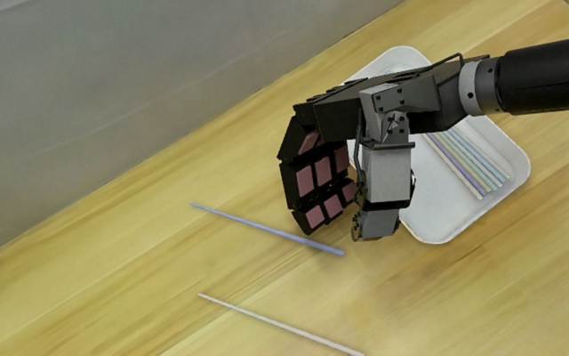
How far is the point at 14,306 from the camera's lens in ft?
2.385

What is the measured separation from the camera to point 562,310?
0.635 meters

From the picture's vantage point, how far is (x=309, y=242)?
2.288 feet

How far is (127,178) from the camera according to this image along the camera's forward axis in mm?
775

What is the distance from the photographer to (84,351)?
0.692 meters

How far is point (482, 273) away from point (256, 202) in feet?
1.113

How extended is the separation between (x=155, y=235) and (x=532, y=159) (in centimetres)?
57.8

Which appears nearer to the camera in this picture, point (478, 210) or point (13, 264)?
point (478, 210)

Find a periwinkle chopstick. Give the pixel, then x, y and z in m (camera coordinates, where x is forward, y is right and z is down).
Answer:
(262, 227), at (0.715, -0.033, 0.074)

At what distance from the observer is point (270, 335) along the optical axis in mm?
669

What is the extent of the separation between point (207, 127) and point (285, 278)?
0.279 meters

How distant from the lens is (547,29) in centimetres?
77.4

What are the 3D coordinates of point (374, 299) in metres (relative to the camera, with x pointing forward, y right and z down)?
(0.668, 0.126, 0.170)

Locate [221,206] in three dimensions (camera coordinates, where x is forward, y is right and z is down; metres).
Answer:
(0.740, -0.097, 0.045)

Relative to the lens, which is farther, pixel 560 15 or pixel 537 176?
pixel 560 15

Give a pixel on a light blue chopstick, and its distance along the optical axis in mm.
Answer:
(500, 178), 693 mm

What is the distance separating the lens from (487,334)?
0.636m

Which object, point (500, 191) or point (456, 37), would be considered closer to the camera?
point (500, 191)

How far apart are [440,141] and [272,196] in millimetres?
269
